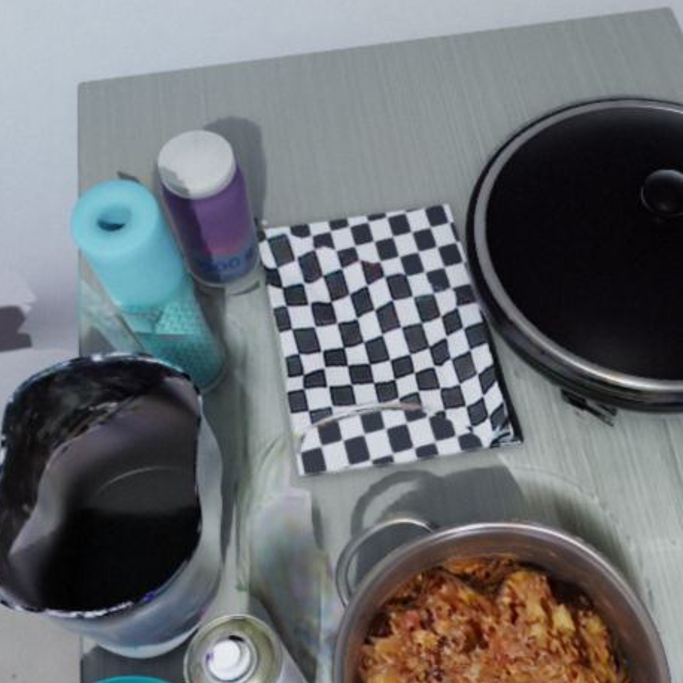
**Is the black round lid at column 612, row 281 nearer the camera than the white spray can at column 240, row 679 is?**
No

**The open grey container at column 72, row 540 or the spot at pixel column 503, row 158: which one is farther away from the camera?**
The spot at pixel column 503, row 158

**If I'm looking through this camera, how far away is the spot at pixel column 8, row 603 (cm)?**
61.3 cm

**What depth does the camera see the spot at pixel column 540, row 476 at (cm)?**
83.1 cm

**I need to know which is nearer the camera, the spot at pixel column 568, row 30 or the spot at pixel column 595, row 298.**
The spot at pixel column 595, row 298

**Compute the norm of the vector from the open grey container at column 72, row 540 to the black round lid at column 612, row 281. (Unit: cm)**
54.7 cm

**how far away is the white spray can at column 240, row 679 from the spot at pixel column 540, row 476
(Unit: cm)**
39.3 cm

**At what distance from the camera does the spot at pixel column 539, row 143 appear (cm)?**
92.9 cm

